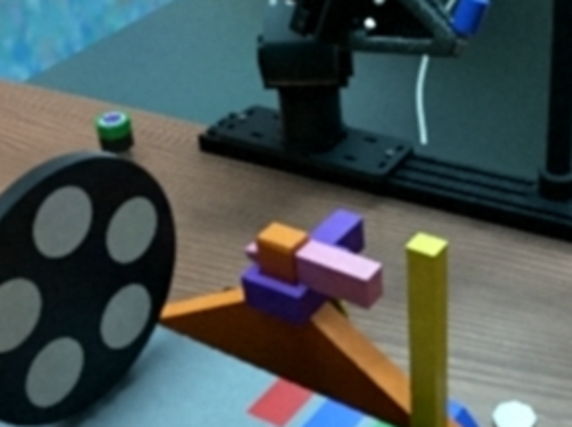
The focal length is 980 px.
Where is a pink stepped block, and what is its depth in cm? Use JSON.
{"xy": [351, 281], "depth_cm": 40.2}
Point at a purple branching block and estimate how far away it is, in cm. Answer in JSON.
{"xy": [299, 297], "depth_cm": 41.5}
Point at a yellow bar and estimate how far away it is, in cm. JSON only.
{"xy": [434, 360], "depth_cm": 37.3}
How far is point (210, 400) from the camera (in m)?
0.390
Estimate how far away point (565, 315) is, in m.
0.772
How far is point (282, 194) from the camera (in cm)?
95.3
